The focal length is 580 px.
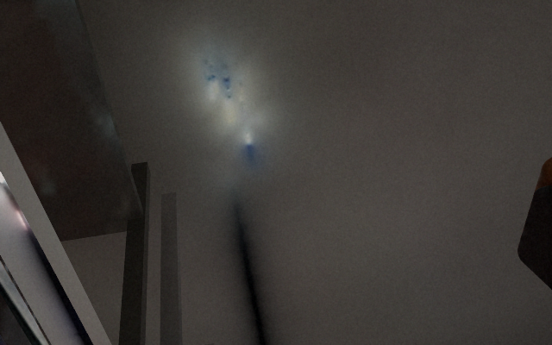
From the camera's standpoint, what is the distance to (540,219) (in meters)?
0.130

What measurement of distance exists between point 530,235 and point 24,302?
1.327 feet

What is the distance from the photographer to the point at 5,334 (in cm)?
46.8

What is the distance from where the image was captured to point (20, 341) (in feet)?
1.620

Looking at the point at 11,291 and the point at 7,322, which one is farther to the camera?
the point at 7,322

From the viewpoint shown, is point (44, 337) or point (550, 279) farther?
point (44, 337)

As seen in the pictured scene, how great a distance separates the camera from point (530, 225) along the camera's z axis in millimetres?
134

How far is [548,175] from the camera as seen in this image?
130 millimetres

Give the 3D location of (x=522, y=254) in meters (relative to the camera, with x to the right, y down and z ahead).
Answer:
(0.059, 0.020, 0.139)

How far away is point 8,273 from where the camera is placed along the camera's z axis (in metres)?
0.419

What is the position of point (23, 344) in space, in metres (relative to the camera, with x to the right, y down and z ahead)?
(-0.218, 0.149, 0.500)

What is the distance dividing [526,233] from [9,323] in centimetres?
45.5

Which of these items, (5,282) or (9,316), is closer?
(5,282)

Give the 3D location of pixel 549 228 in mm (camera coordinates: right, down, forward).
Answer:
(61, 12, 128)

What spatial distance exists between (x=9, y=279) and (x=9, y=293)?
0.017m

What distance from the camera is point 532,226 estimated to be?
5.24 inches

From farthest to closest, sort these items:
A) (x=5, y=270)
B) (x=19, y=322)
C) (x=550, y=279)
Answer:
(x=19, y=322)
(x=5, y=270)
(x=550, y=279)

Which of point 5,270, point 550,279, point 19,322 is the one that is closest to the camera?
point 550,279

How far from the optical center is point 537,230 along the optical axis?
0.432 ft

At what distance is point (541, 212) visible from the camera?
12.9cm
